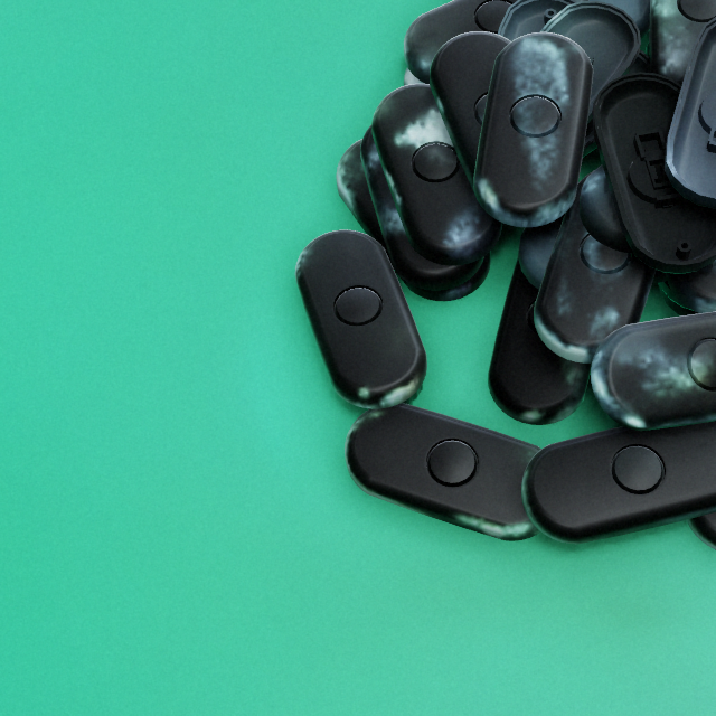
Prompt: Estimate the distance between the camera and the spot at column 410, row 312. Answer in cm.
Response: 30.4 cm.

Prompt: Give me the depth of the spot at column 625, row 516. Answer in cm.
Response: 27.7 cm.

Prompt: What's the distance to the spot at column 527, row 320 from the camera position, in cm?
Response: 30.5 cm.

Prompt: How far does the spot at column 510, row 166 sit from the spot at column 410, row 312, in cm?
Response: 3.9 cm.

